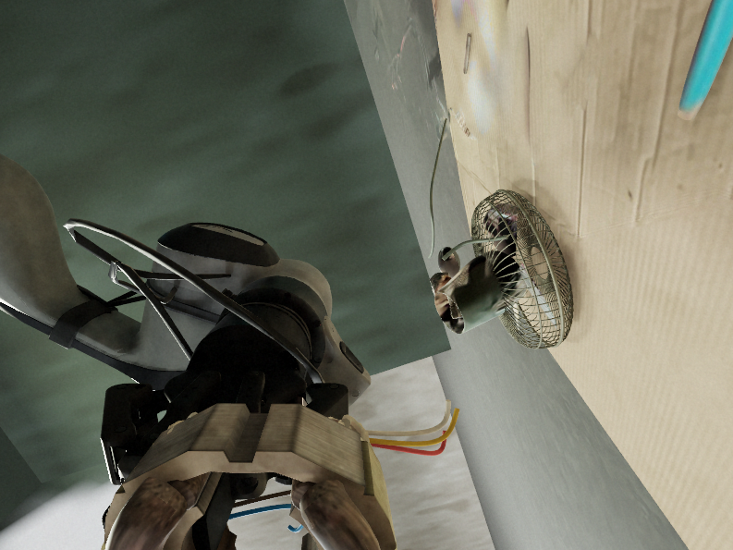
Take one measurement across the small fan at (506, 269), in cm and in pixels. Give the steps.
True size ≈ 16.3 cm
Opposite edges: (497, 315), (521, 196)
Apparent size = √((521 − 497)² + (315 − 196)²) = 121 px
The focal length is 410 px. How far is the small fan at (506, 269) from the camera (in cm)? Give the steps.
Depth = focal length × true size / apparent size = 410 × 16.3 / 121 = 55.2 cm
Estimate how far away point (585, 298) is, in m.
0.48
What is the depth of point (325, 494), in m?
0.12
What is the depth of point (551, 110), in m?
0.41
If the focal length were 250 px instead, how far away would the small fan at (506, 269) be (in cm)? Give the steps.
Depth = focal length × true size / apparent size = 250 × 16.3 / 121 = 33.7 cm
